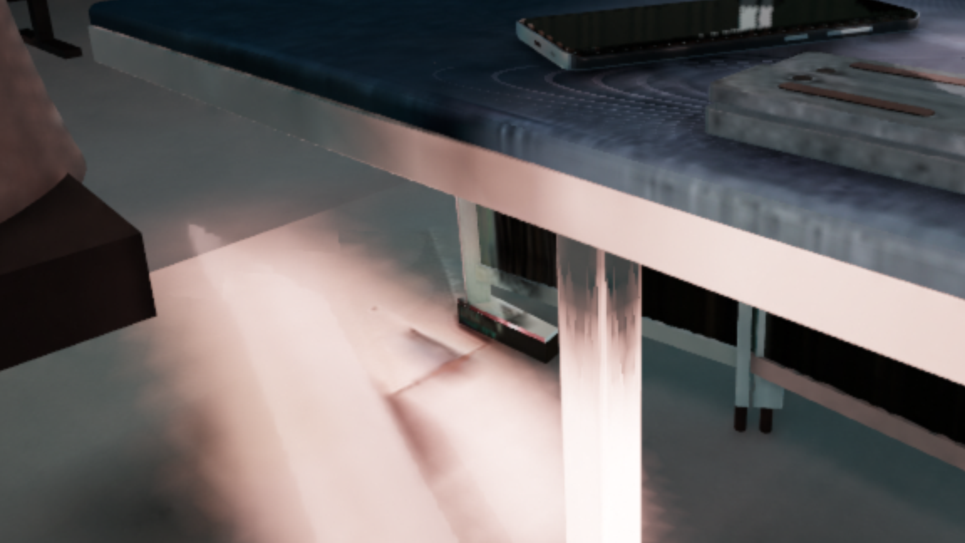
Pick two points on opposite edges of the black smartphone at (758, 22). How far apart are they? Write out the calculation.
True span ≈ 16.5 cm
Opposite edges: (529, 46), (904, 8)
Apparent span = √((904 − 529)² + (46 − 8)²) = 377 px
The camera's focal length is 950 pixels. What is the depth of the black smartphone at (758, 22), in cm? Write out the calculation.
Depth = focal length × true span ÷ apparent span = 950 × 16.5 ÷ 377 = 41.6 cm
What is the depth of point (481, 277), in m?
1.65
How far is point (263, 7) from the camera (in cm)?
53.1
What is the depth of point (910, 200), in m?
0.24
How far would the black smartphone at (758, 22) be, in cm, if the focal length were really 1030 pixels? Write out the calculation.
Depth = focal length × true span ÷ apparent span = 1030 × 16.5 ÷ 377 = 45.1 cm
